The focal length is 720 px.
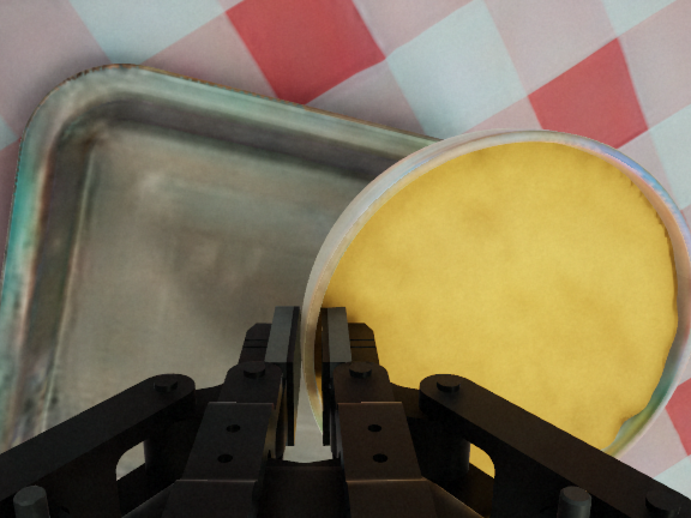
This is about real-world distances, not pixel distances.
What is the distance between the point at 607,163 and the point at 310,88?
4.20 inches

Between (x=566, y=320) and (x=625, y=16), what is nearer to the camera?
(x=566, y=320)

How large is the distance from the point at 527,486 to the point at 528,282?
0.280 feet

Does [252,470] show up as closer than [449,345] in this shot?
Yes

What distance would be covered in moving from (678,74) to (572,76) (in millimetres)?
45

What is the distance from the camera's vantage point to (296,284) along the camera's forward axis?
0.903 feet

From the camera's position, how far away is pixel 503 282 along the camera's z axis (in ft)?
0.669

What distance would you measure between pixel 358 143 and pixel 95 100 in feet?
0.287

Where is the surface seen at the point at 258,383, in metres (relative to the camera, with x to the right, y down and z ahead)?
(-0.018, 0.026, 0.151)

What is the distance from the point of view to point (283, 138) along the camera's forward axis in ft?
0.810

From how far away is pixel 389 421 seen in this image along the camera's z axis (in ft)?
0.421

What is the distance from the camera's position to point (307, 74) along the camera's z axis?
25.2cm

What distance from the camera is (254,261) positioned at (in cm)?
26.8

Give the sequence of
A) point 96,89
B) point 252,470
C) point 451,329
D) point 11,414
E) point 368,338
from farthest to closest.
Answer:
1. point 11,414
2. point 96,89
3. point 451,329
4. point 368,338
5. point 252,470

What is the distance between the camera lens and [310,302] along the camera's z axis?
0.185 meters

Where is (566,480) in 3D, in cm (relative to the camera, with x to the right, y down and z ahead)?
(3.7, 3.7, 12.2)

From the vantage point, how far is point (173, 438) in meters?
0.147
